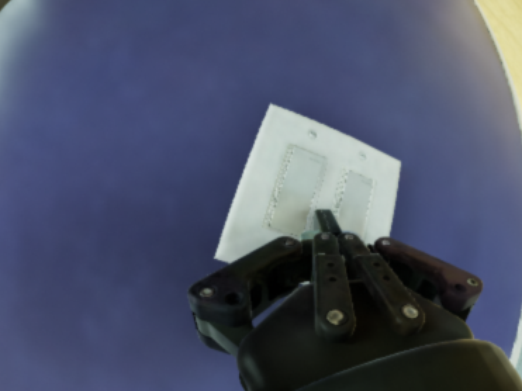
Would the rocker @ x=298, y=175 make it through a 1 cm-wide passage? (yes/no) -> no
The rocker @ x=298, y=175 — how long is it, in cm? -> 6.1
